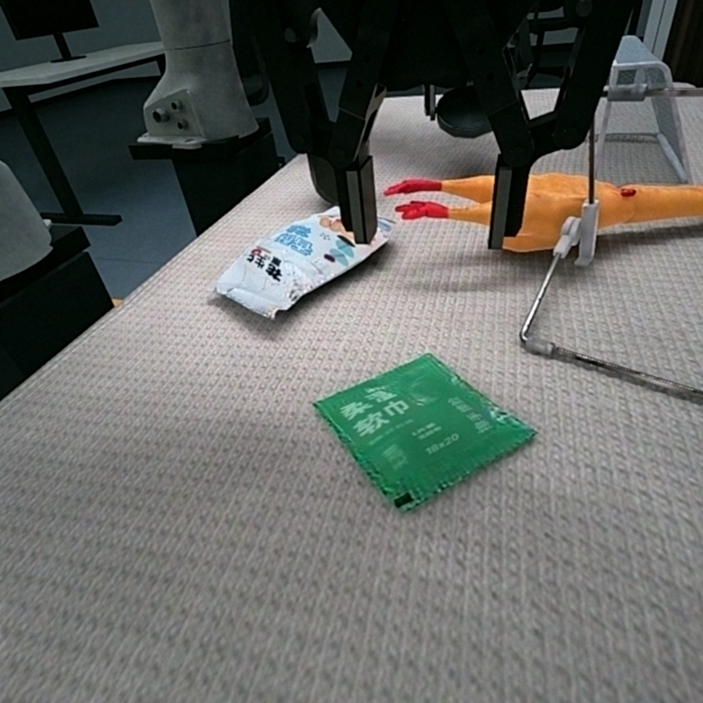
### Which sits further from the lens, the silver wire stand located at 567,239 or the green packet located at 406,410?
The silver wire stand

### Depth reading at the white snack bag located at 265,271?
40.8 centimeters

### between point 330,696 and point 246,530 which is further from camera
Point 246,530

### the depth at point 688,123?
68.5 centimeters

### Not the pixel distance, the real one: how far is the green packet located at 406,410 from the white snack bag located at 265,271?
19.3 centimeters

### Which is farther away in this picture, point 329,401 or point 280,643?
Point 329,401

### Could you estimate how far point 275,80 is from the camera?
19.5 centimeters

